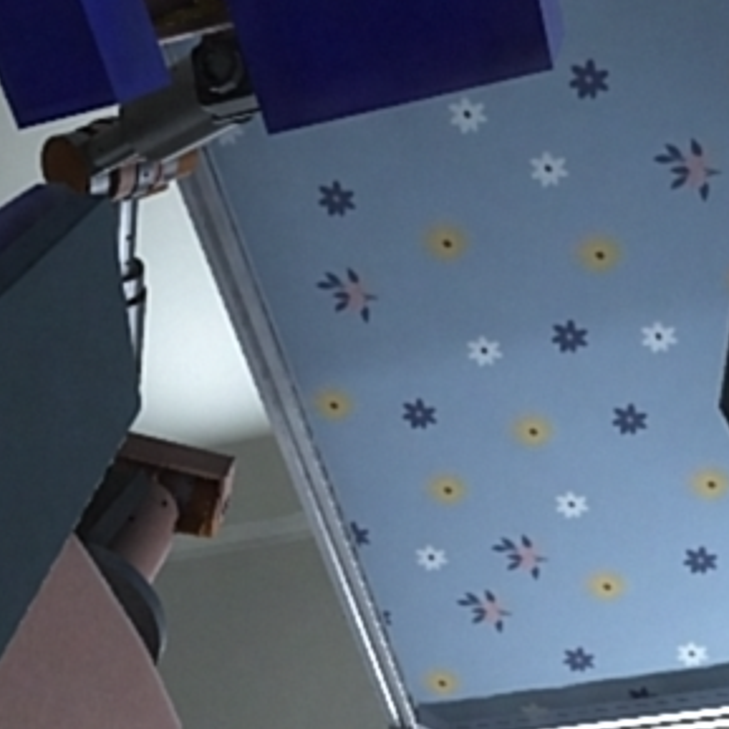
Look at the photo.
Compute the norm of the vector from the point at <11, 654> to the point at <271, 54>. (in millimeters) Around 553 millimeters
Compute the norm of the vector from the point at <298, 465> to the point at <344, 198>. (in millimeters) Around 322 millimeters
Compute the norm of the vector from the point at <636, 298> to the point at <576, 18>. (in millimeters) Around 301 millimeters
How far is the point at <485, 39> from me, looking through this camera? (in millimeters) Around 79 millimeters
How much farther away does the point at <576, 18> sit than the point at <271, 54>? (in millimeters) Around 714 millimeters
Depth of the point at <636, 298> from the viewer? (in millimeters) Around 917 millimeters
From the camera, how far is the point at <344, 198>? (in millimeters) Around 912 millimeters
